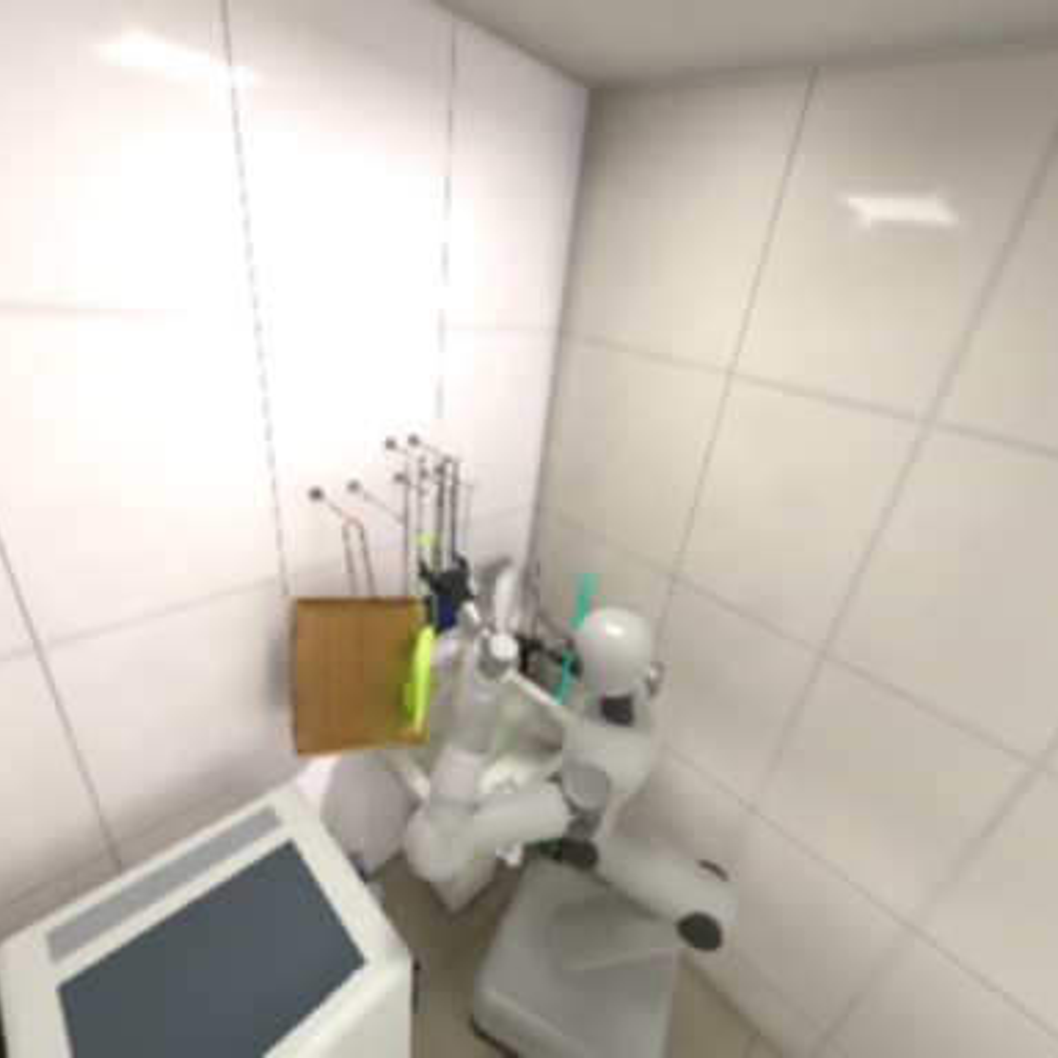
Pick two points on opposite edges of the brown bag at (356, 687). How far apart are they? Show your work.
True size: about 39.3 cm
Edge pixels: (346, 598), (364, 752)
Size in the image = sqrt((364 - 346)^2 + (752 - 598)^2) = 155 px
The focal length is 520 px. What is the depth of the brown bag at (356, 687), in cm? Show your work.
Distance from the camera = focal length * true size / size in the image = 520 * 39.3 / 155 = 131.8 cm
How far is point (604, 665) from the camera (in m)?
1.11
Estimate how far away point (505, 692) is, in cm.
192.8
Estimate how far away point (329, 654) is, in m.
1.24
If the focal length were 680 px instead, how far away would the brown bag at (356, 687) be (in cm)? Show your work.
Distance from the camera = focal length * true size / size in the image = 680 * 39.3 / 155 = 172.4 cm
